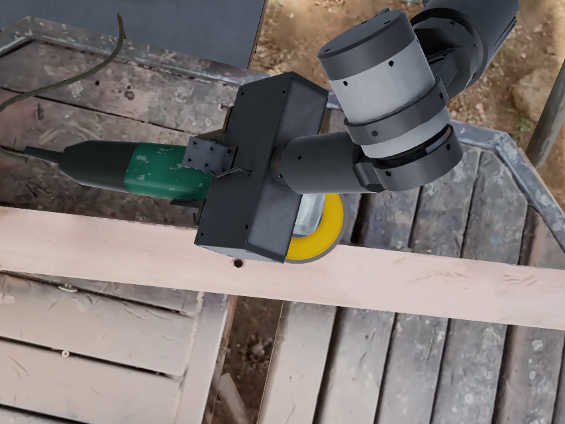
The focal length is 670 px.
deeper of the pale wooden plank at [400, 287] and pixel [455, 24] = the pale wooden plank at [400, 287]
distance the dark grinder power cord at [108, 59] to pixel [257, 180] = 14.9 in
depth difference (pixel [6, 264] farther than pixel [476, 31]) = 10.0 in
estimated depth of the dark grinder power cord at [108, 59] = 32.6 in
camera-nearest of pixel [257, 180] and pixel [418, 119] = pixel [418, 119]
